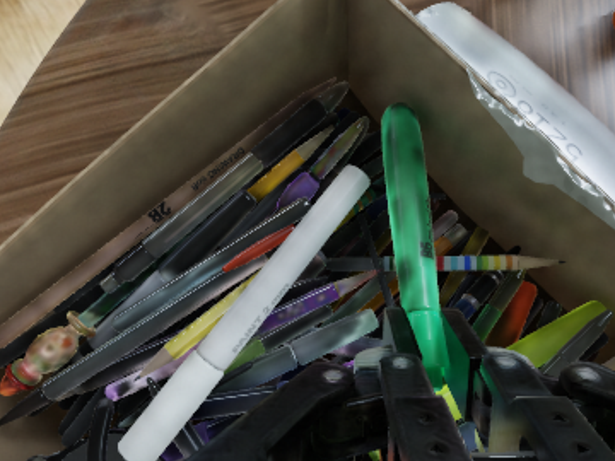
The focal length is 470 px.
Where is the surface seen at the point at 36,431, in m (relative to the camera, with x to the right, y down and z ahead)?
(-0.123, 0.092, 0.218)

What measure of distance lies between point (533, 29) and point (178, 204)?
0.222 meters

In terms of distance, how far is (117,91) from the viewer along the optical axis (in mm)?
278

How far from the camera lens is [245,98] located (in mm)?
193

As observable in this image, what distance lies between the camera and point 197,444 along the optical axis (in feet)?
0.617

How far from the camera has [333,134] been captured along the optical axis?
0.754ft

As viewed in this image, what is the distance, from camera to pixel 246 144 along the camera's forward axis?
0.701 feet

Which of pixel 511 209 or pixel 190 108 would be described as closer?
pixel 190 108

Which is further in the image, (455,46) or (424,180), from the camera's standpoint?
(455,46)

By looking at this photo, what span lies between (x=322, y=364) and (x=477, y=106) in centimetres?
10.7

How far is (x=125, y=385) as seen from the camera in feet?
0.665

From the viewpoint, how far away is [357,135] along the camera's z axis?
21.4 cm

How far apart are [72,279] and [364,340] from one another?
0.427ft

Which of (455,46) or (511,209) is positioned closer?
(511,209)

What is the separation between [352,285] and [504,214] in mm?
83

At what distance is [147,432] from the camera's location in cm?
17.3

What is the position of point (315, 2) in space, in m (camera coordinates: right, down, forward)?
(0.003, -0.083, 0.172)

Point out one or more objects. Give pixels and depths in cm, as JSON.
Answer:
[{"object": "lime highlighter", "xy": [535, 344], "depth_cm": 19.5}, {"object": "green marker", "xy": [421, 309], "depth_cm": 15.8}, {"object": "clear pen", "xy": [193, 209], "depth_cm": 20.5}]
